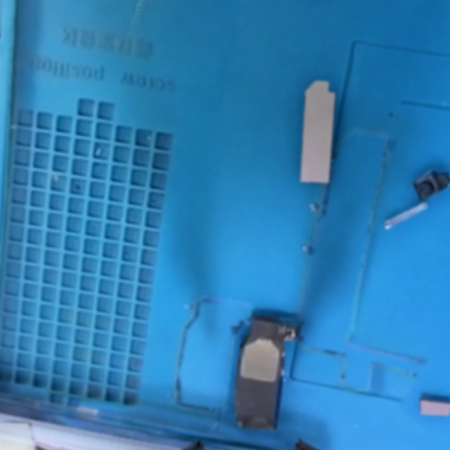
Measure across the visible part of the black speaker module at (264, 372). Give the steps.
Actual span ~ 1.9 cm
Edge pixels: (237, 366), (283, 376)
Span in pixels = sqrt((283 - 237)**2 + (376 - 366)**2) = 47 px
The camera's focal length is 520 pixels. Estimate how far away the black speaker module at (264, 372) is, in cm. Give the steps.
Depth = focal length * actual span / span in pixels = 520 * 1.9 / 47 = 21.0 cm
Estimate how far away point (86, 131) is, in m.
0.208
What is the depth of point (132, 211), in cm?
21.2
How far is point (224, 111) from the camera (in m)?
0.202
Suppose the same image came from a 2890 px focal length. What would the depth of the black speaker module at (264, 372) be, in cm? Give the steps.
Depth = focal length * actual span / span in pixels = 2890 * 1.9 / 47 = 116.8 cm
